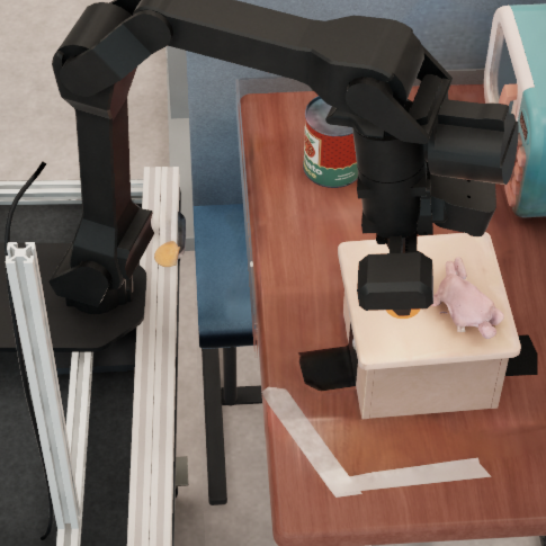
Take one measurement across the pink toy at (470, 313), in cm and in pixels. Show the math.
Physical size: about 7.5 cm
Opposite edges: (443, 278), (489, 338)
Size in pixels = sqrt((489 - 443)^2 + (338 - 278)^2) = 76 px
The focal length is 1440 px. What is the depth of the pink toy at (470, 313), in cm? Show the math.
Distance = focal length * physical size / size in pixels = 1440 * 7.5 / 76 = 142.1 cm
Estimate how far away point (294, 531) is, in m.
1.326
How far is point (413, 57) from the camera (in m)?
1.119
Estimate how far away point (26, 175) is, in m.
2.566
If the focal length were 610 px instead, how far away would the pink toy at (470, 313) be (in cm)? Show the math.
Distance = focal length * physical size / size in pixels = 610 * 7.5 / 76 = 60.2 cm
